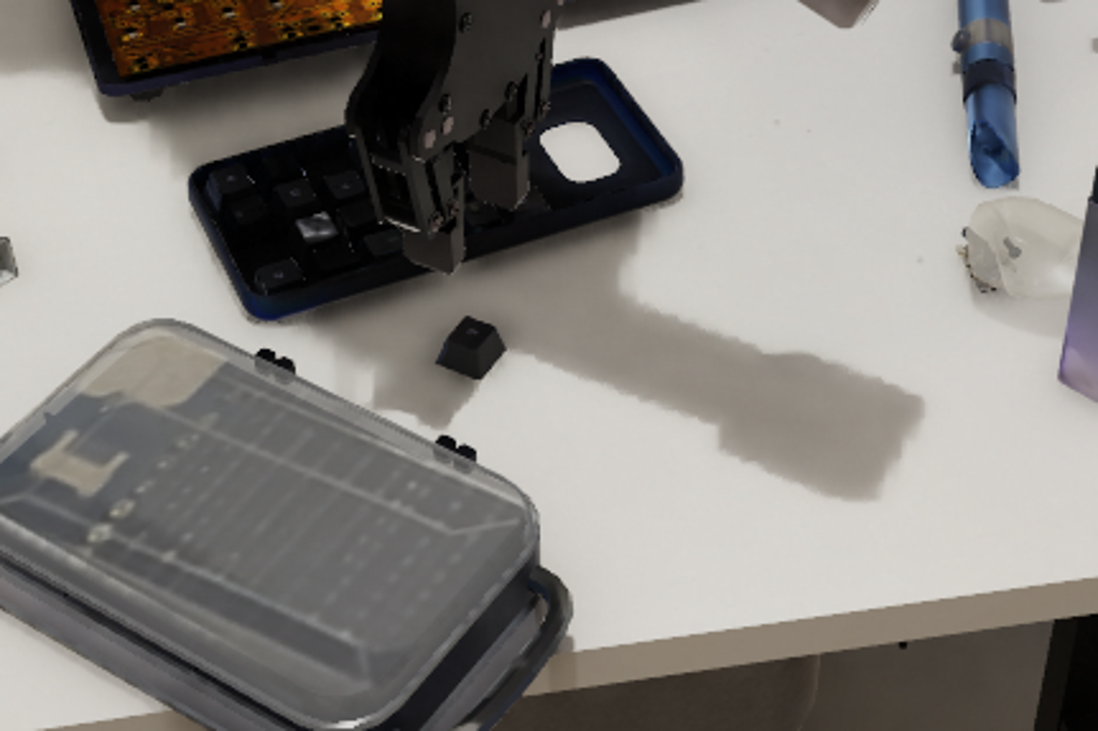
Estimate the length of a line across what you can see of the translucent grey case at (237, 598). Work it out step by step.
True size ≈ 10.5 cm
Edges: (173, 710), (352, 402)
Apparent size = √((352 − 173)² + (710 − 402)²) = 356 px
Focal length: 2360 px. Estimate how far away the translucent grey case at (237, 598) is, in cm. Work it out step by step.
Distance = focal length × true size / apparent size = 2360 × 10.5 / 356 = 69.6 cm
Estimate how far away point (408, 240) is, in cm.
73.9
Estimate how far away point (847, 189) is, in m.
0.869
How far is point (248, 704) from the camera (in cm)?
67.7
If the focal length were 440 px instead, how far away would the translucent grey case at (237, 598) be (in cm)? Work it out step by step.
Distance = focal length × true size / apparent size = 440 × 10.5 / 356 = 13.0 cm
